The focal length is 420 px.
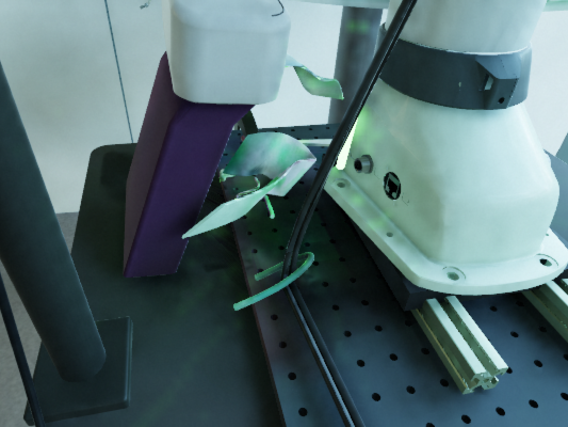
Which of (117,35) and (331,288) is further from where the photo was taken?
(117,35)

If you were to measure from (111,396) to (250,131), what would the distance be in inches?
13.75

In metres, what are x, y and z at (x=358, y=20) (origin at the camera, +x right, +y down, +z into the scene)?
(0.142, -0.368, 0.807)

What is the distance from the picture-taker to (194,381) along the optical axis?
0.292 m

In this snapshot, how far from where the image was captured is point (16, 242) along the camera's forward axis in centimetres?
19.5

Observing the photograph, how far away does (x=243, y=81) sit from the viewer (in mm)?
280

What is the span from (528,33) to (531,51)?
0.065ft

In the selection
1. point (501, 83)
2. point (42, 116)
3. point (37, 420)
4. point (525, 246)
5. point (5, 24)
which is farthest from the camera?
point (42, 116)

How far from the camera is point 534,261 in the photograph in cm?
33.1

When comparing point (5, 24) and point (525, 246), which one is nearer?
point (525, 246)

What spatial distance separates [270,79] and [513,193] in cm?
18.8

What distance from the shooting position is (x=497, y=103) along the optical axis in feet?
1.004

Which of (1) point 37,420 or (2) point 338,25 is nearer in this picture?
(1) point 37,420

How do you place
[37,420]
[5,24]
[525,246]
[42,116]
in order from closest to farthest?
[37,420] < [525,246] < [5,24] < [42,116]

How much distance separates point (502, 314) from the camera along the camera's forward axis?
346 mm

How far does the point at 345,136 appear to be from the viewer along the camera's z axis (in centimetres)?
30.9

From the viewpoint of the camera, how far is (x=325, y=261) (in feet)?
1.246

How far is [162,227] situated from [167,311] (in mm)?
69

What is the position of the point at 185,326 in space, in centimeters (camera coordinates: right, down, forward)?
(-7.8, 8.9, 32.8)

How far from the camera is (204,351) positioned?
311 millimetres

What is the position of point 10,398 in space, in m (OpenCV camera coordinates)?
(-0.779, 0.526, 1.146)

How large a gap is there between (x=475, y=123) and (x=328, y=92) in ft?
0.544

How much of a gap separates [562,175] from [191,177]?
0.489 meters
